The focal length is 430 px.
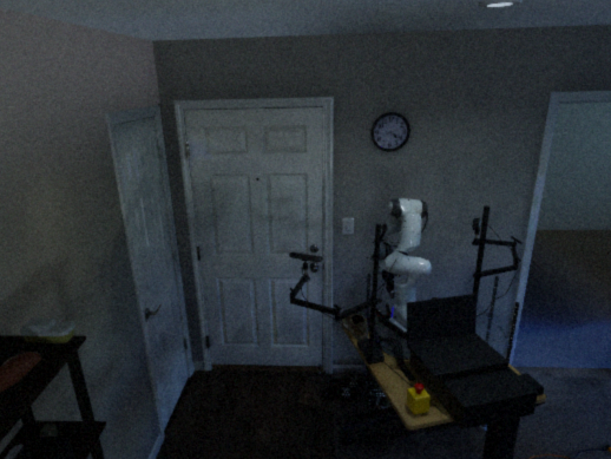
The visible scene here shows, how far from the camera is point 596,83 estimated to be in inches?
107.62

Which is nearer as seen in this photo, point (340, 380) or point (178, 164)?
point (178, 164)

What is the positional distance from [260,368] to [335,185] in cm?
164.2

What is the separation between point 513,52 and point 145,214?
8.007 feet

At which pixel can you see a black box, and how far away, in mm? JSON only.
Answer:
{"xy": [465, 397], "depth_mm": 1794}

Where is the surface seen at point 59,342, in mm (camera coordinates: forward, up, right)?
(1355, -362, -788)

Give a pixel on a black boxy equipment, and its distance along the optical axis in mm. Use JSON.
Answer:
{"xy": [454, 333], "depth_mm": 2155}

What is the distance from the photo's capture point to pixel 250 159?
117.06 inches

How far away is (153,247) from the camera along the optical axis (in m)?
2.769

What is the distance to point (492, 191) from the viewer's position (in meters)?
2.976

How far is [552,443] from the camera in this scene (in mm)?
2799

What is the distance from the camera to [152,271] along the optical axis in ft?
9.026

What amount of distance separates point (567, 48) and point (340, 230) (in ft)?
5.774

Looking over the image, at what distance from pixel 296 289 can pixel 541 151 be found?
191.0 centimetres

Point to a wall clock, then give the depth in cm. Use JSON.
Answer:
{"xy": [383, 132], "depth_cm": 285.8}

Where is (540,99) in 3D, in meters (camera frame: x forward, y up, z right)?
(2.776, 0.805, 1.461)

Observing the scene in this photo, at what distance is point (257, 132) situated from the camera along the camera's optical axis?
2.913 m

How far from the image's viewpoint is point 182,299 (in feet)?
10.667

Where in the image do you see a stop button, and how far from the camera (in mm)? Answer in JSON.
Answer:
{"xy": [419, 395], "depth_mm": 1847}

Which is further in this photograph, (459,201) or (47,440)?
(459,201)
